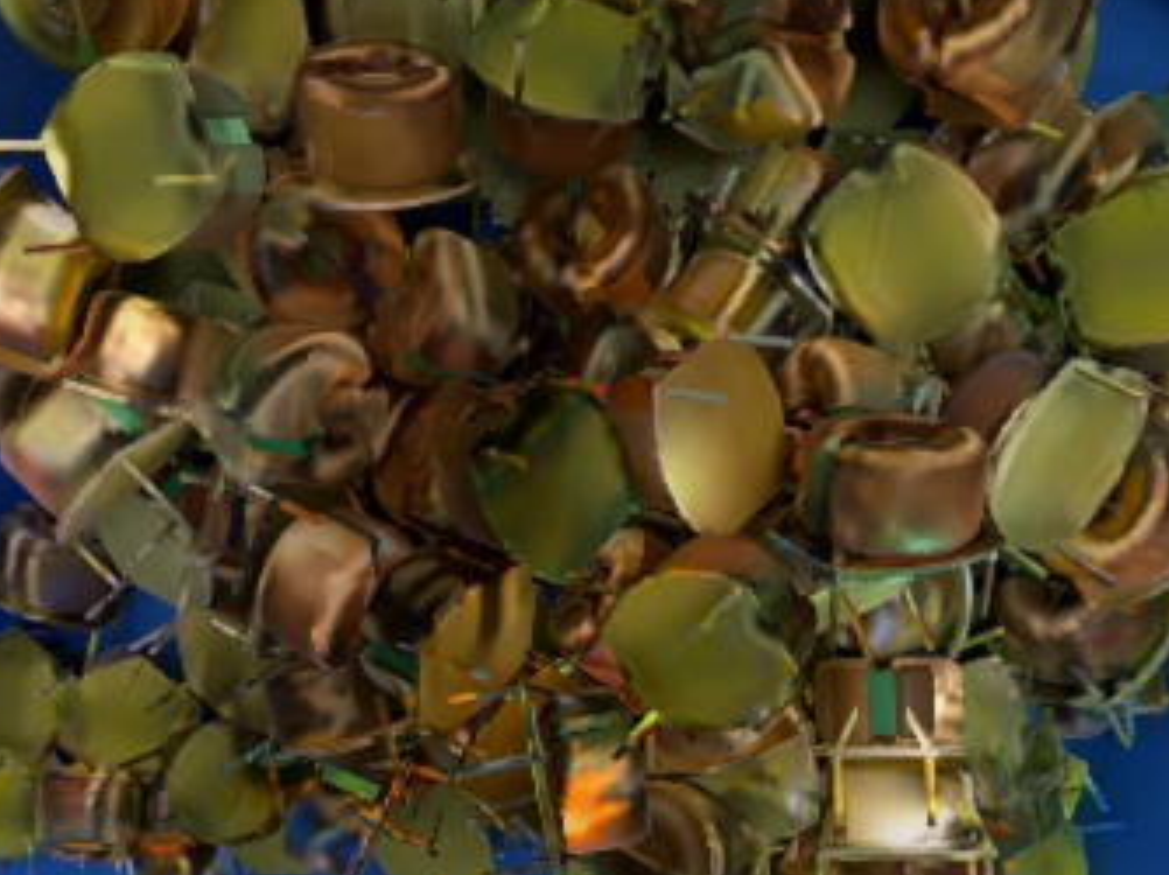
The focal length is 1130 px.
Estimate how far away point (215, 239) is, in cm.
17.8
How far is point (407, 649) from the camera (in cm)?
18.2
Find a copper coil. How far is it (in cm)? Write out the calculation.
Position in the image: (558, 512)
Edge pixels: (473, 404), (615, 532)
Span in pixels = √((615 − 473)² + (532 − 404)²) = 191 px
Real span ≈ 3.1 cm
Depth = focal length × real span ÷ span in pixels = 1130 × 3.1 ÷ 191 = 18.3 cm
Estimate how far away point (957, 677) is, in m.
0.20
